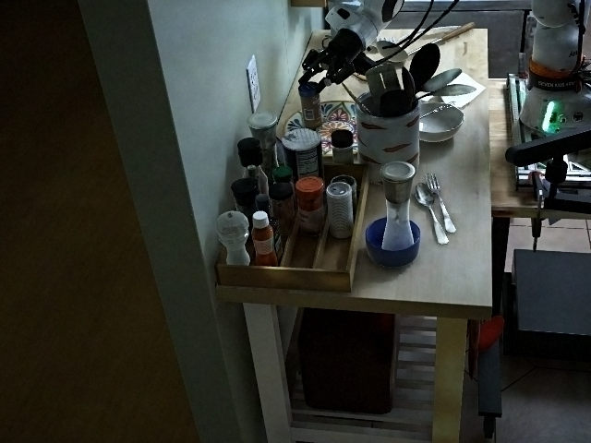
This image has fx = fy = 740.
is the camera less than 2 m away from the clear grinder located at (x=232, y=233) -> yes
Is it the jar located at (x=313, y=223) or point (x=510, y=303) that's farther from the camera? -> point (x=510, y=303)
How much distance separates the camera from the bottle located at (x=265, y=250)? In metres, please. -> 1.40
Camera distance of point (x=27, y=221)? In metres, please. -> 3.27
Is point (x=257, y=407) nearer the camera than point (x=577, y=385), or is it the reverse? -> point (x=257, y=407)
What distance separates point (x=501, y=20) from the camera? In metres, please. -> 2.46
